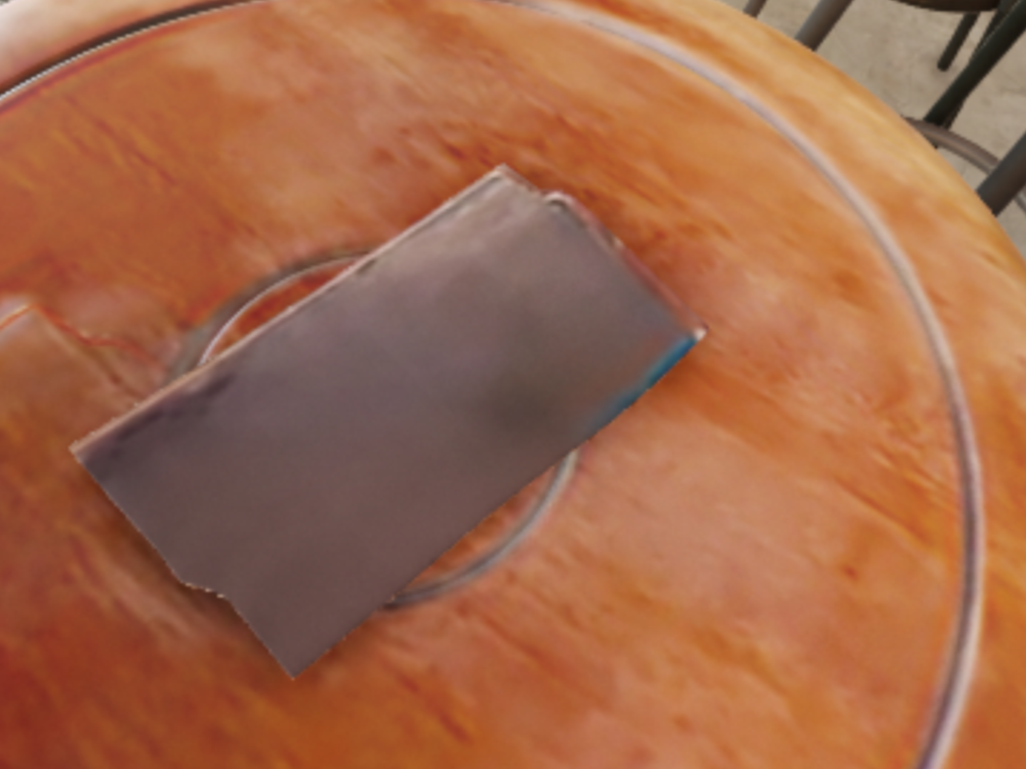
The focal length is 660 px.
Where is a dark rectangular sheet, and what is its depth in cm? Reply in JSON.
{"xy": [492, 373], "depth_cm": 14.1}
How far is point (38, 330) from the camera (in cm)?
14.4
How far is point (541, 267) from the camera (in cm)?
14.9
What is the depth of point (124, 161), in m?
0.160
